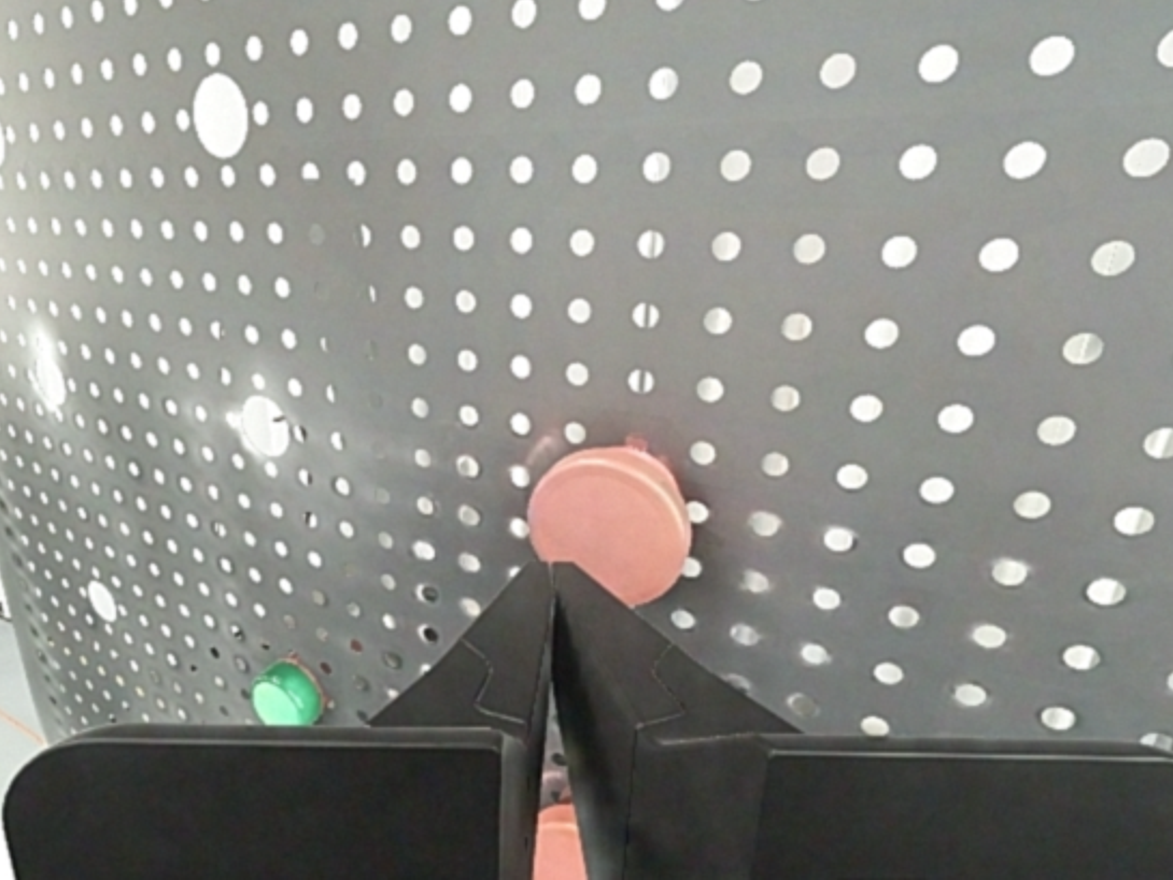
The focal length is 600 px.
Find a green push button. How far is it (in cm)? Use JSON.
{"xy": [298, 704], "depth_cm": 22.4}
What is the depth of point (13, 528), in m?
0.318
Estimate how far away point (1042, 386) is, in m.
0.113
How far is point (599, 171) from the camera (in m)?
0.133
